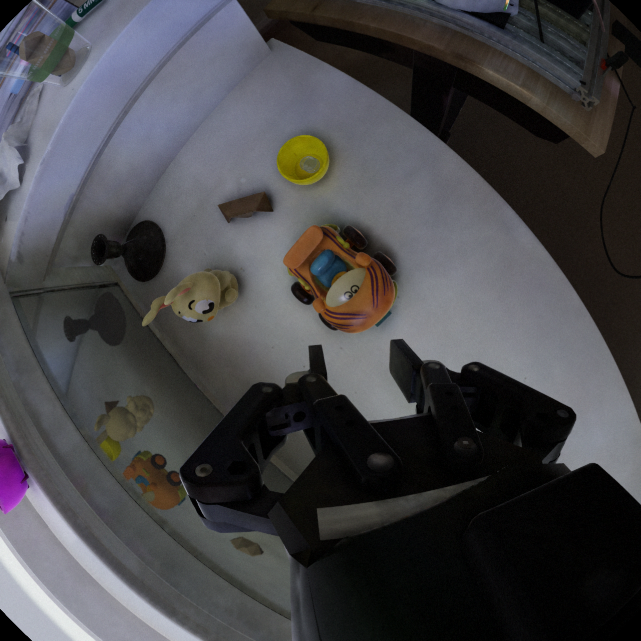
The z-distance from the camera to the cream bunny toy at (204, 303) is 28.2 cm.
The photo places the yellow cup at (288, 163) at a depth of 31.9 cm.
From the camera, the black candle holder at (138, 249) is more distant than the orange toy car at (330, 277) by 7.0 cm.
The estimated depth of the surface at (494, 568) from the camera is 2.2 cm.
